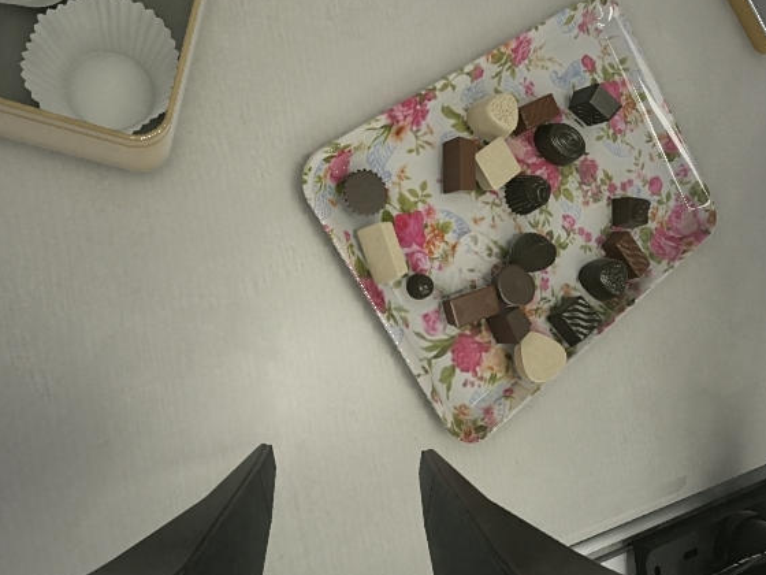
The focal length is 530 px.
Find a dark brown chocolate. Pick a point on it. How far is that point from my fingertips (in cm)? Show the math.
Where the fingertips would meet: pixel (342, 440), depth ≈ 13.3 cm
Dark brown chocolate: pixel (504, 325), depth ≈ 34.3 cm
Forward = object depth − fingertip depth = 34.3 − 13.3 = 21.0 cm
Right of the fingertips ≈ 9.8 cm
Down from the fingertips ≈ -0.6 cm
Distance = √(forward² + right² + down²) = √(21.0² + 9.8² + (-0.6)²) = 23.2 cm
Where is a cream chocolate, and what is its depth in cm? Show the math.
Location: (491, 123)
Edges: (468, 123), (518, 112)
Apparent span = √((518 − 468)² + (123 − 112)²) = 51 px
Physical span ≈ 3.3 cm
Distance = focal length × physical span / apparent span = 530 × 3.3 / 51 = 34.3 cm
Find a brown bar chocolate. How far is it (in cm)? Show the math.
Location: (456, 169)
Edges: (458, 135), (458, 192)
Apparent span = 192 − 135 = 57 px
Physical span ≈ 3.6 cm
Distance = focal length × physical span / apparent span = 530 × 3.6 / 57 = 33.5 cm
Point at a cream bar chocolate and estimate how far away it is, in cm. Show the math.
Location: (390, 269)
Edges: (373, 224), (392, 280)
Apparent span = √((392 − 373)² + (280 − 224)²) = 59 px
Physical span ≈ 3.5 cm
Distance = focal length × physical span / apparent span = 530 × 3.5 / 59 = 31.4 cm
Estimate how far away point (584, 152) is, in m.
0.378
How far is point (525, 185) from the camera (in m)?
0.353
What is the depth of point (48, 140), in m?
0.254
